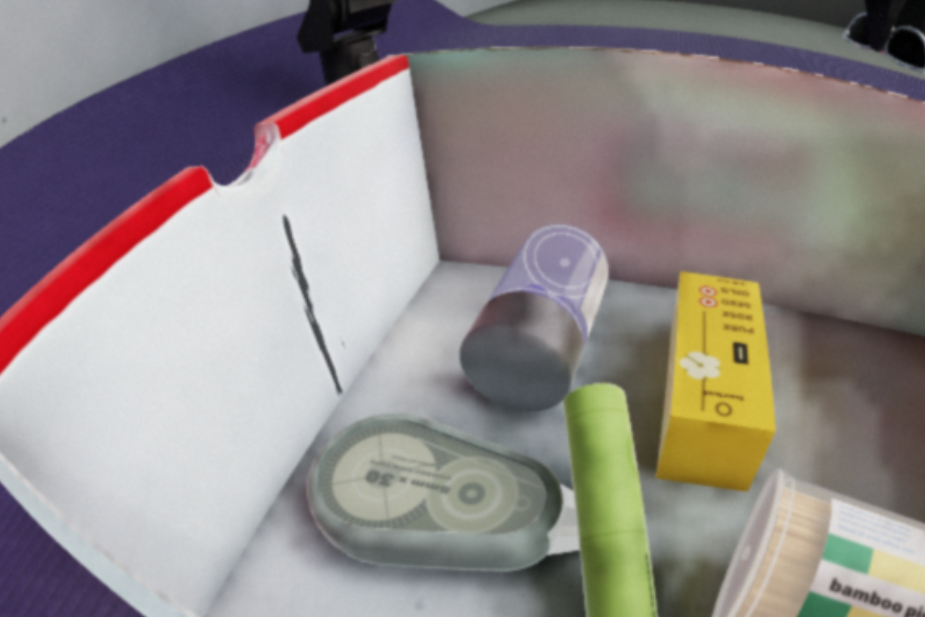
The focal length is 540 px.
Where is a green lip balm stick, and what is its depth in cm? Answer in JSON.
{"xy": [611, 533], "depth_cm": 11.8}
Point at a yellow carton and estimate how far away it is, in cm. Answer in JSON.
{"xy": [730, 438], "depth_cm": 13.8}
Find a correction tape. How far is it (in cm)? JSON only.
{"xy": [370, 472], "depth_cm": 15.1}
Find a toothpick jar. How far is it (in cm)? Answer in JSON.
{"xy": [880, 611], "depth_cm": 8.2}
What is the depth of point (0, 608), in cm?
13.2
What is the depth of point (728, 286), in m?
0.18
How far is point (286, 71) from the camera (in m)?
0.57
